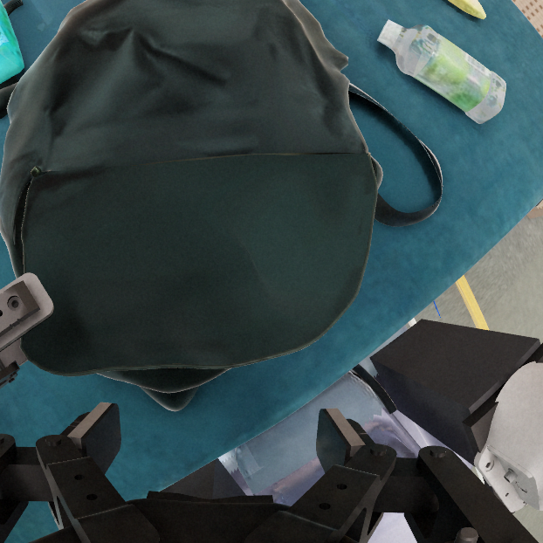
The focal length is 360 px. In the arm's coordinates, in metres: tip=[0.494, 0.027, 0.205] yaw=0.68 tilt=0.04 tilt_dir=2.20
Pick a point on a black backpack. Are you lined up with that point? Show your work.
Black backpack: at (251, 221)
Going straight down, the gripper lands at: (224, 359)
Error right in the picture ≈ 0.017 m
Error up in the picture ≈ 0.099 m
Picture right, in the arm's axes = (cos(yaw), sin(yaw)) = (cos(0.68), sin(0.68)) = (0.778, 0.629)
Picture up, in the arm's axes = (-sin(yaw), cos(yaw)) = (-0.629, 0.778)
Move = error right × picture right + error up × picture up = 0.017 × (0.778, 0.629) + 0.099 × (-0.629, 0.778) = (-0.049, 0.088) m
New position = tip + move = (0.494, 0.027) + (-0.049, 0.088) = (0.445, 0.115) m
Length of the move = √((-0.049)² + 0.088²) = 0.101 m
Lined up (within 0.02 m)? 0.101 ≥ 0.02, so no
